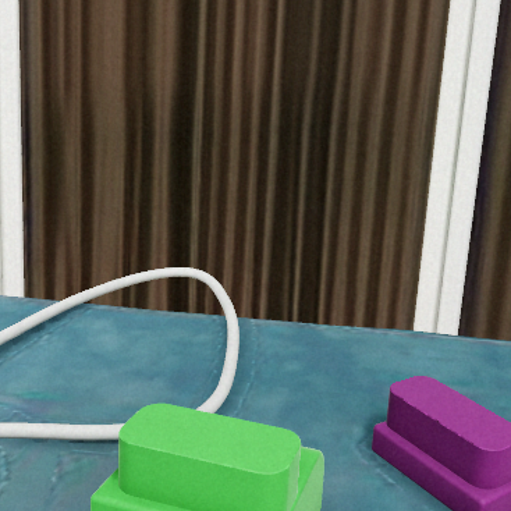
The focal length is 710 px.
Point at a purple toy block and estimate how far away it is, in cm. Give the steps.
Position in the image: (429, 411)
Edges: (424, 490), (485, 408)
Size in pixels = √((485 − 424)² + (490 − 408)²) = 102 px
Actual size ≈ 4.1 cm
Distance from the camera = focal length × actual size ÷ size in pixels = 710 × 4.1 ÷ 102 = 28.5 cm
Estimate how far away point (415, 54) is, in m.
0.747
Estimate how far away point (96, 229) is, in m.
0.876
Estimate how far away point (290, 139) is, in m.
0.796
